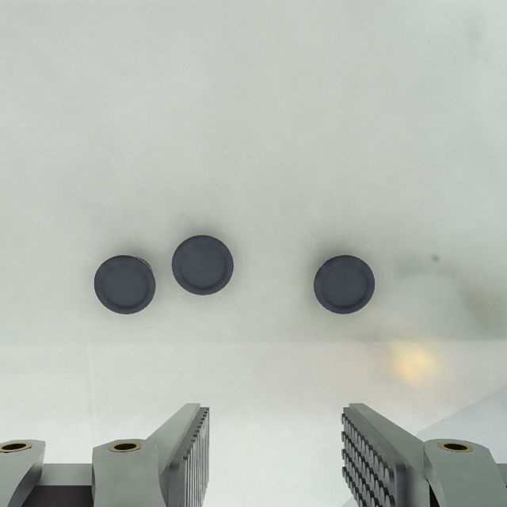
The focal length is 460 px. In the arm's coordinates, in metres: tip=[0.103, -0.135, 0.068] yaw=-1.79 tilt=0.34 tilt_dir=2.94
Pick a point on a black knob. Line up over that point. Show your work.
Black knob: at (332, 286)
Spot straight below the gripper: (267, 348)
Gap right in the image ≈ 0.025 m
Gap up in the image ≈ 0.034 m
Image right, in the arm's axes = (cos(yaw), sin(yaw)) = (cos(-1.79), sin(-1.79)) = (-0.217, -0.976)
Image up, in the arm's axes = (-sin(yaw), cos(yaw)) = (0.976, -0.217)
Move = gap right * image right + gap up * image up = 0.025 * (-0.217, -0.976) + 0.034 * (0.976, -0.217) = (0.028, -0.032) m
Goal = tip + move = (0.103, -0.135) + (0.028, -0.032) = (0.131, -0.167) m
Length of the move = sqrt(0.028^2 + (-0.032)^2) = 0.043 m
Already lined up (within 0.02 m)? 0.043 >= 0.02, so no
